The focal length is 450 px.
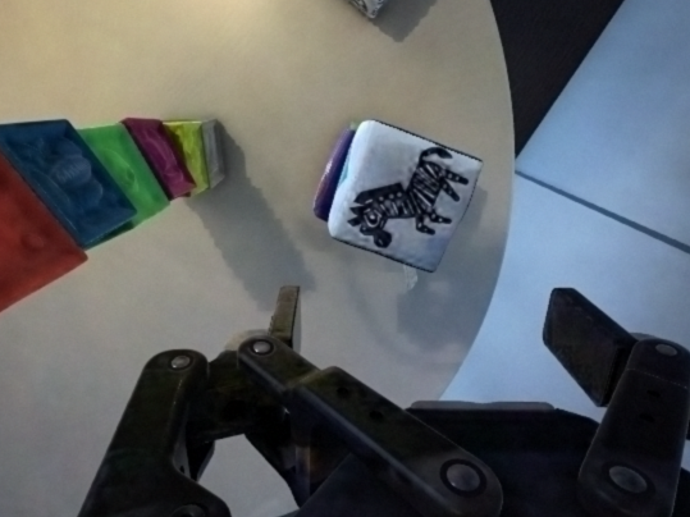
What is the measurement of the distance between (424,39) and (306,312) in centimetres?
29.0

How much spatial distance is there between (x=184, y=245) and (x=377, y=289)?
208 millimetres

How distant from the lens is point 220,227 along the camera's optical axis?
0.455 m

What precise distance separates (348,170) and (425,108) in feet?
0.547

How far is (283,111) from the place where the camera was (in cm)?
41.7

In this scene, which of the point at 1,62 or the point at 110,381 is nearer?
the point at 1,62

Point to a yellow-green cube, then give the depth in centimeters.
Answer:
(188, 151), 34.2 centimeters

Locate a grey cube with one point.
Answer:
(213, 179)

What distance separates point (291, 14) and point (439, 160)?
0.703ft

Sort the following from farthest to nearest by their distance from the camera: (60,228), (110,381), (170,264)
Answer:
1. (110,381)
2. (170,264)
3. (60,228)

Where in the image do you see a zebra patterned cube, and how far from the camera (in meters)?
(384, 172), 0.278 meters

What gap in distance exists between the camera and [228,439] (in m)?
0.551

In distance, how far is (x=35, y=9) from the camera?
0.382 m

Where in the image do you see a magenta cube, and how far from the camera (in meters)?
(161,145), 0.301 meters

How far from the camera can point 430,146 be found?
276mm

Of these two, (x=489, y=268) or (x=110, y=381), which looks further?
(x=110, y=381)

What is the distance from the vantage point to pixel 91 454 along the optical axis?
557 millimetres

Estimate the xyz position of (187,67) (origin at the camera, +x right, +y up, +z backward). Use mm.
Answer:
(-142, 173, -402)

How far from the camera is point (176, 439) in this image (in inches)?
3.20

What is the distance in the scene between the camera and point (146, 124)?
293mm

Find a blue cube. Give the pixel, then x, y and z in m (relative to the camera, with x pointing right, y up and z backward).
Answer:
(68, 177), at (-0.119, 0.035, -0.189)

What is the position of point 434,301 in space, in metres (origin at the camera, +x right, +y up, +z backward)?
(0.097, -0.047, -0.489)
